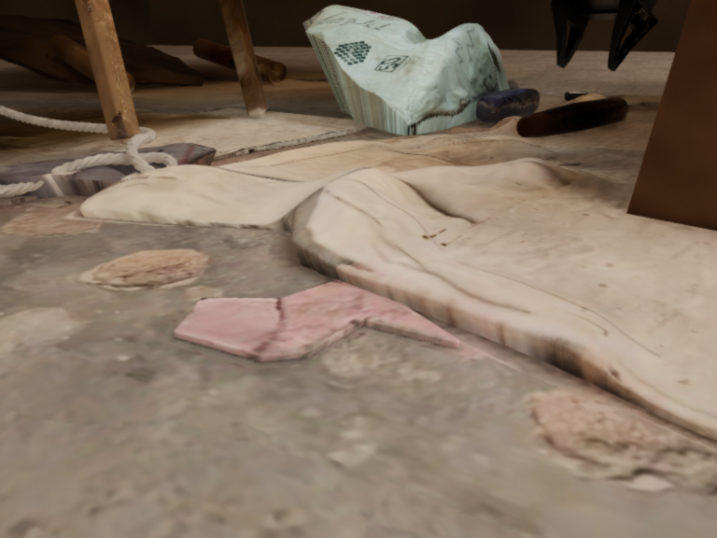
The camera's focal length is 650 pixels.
Could you estimate how far the light green sack at pixel 409,81 is from the camera? Use cm. Leave out the unit.
Answer: 89
What depth would a depth sensor at the camera report for pixel 590,97? Use cm. Leave out the unit.
Answer: 105
What's the distance to pixel 436,234 from the camera position? Use cm. Leave out the unit.
Answer: 42
how far apart the flat pink scrap at pixel 325,322 and the dark brown stick at pixel 563,120
Use cm. Leave out the unit.
Answer: 59
At what distance from the camera does pixel 520,242 appear? Use cm. Leave out the unit.
Answer: 42
In terms of distance to the camera, which is greater: the dark brown stick at pixel 563,120 or pixel 716,359?
Answer: dark brown stick at pixel 563,120
